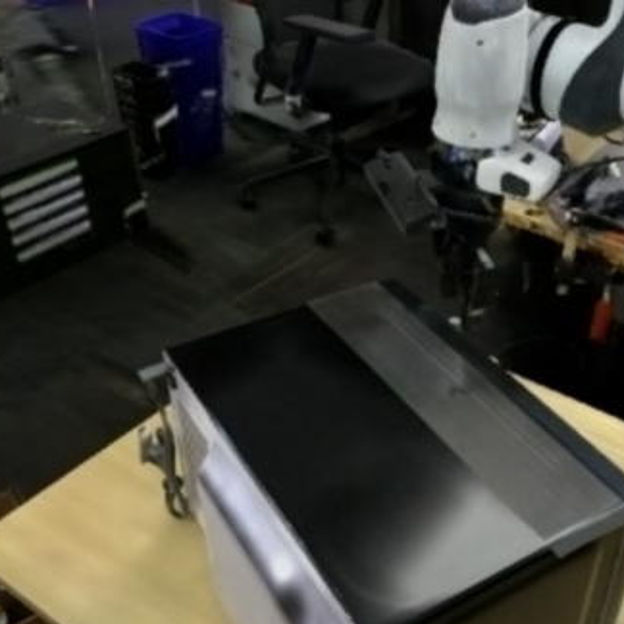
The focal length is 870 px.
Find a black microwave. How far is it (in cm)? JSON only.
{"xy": [378, 559], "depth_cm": 70.8}
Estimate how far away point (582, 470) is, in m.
0.803
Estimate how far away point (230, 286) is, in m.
2.682
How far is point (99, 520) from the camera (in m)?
1.057
